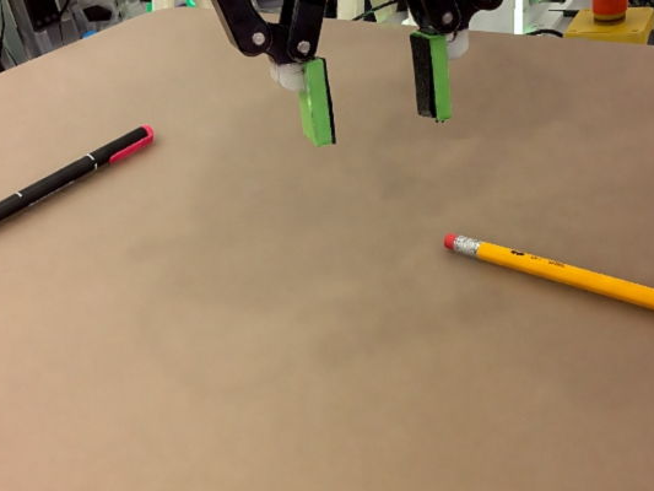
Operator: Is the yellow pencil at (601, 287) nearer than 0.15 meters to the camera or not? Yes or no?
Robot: No.
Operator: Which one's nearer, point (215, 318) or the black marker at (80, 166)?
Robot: point (215, 318)
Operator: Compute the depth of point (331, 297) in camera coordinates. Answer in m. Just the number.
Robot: 0.338
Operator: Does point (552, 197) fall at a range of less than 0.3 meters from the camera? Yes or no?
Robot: No.
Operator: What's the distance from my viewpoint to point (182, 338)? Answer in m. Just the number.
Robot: 0.330
